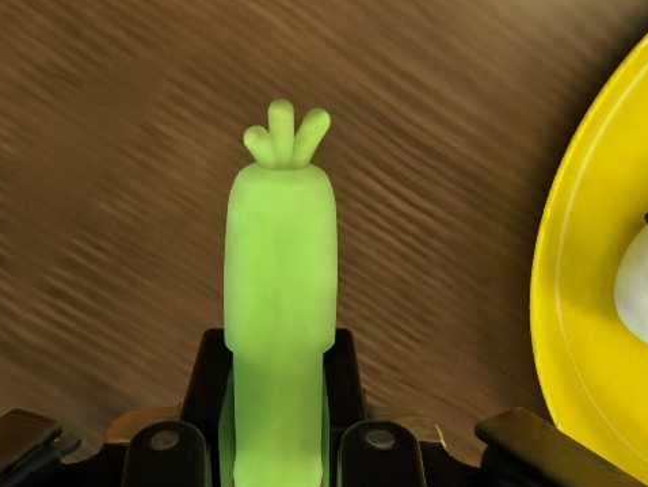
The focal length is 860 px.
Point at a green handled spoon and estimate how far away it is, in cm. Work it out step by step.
Position in the image: (286, 210)
Endpoints: (224, 318), (335, 318)
Apparent size = 335 - 224 = 111 px
Physical size ≈ 2.1 cm
Distance = focal length * physical size / apparent size = 860 * 2.1 / 111 = 16.3 cm
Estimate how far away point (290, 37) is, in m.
0.212
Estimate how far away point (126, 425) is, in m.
0.143
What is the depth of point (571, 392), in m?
0.234
